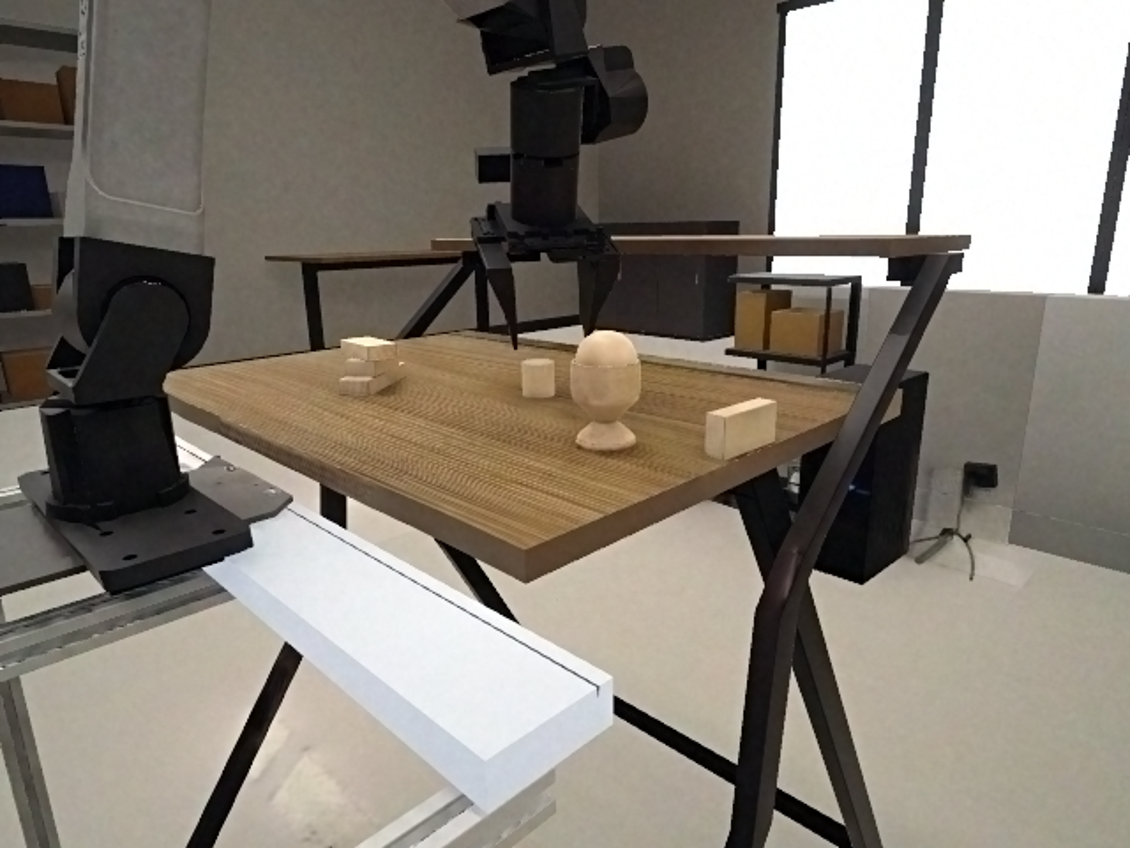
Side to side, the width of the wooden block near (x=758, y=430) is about 0.03m.
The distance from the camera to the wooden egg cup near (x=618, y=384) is 0.47m.
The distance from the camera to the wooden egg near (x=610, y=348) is 0.47m.
